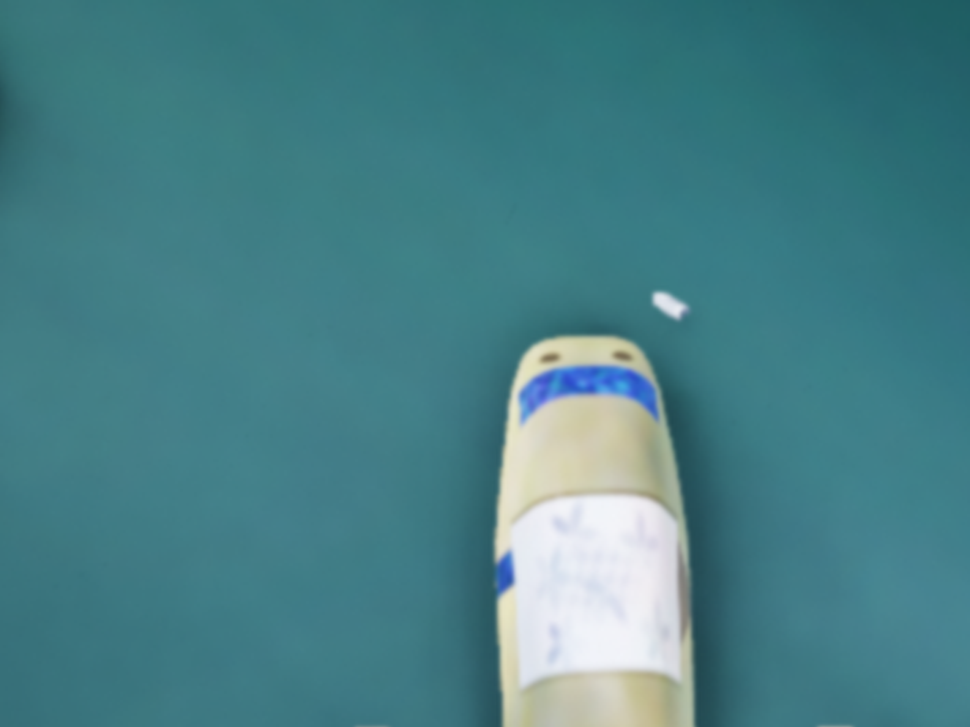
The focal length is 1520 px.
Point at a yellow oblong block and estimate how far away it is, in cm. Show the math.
Pixel: (616, 580)
Edges: (500, 626), (691, 619)
Apparent size = sqrt((691 - 500)^2 + (626 - 619)^2) = 191 px
True size: about 2.9 cm
Distance = focal length * true size / apparent size = 1520 * 2.9 / 191 = 23.1 cm
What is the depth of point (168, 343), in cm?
26.7
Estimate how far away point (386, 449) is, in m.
0.261
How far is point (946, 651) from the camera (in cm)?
25.2
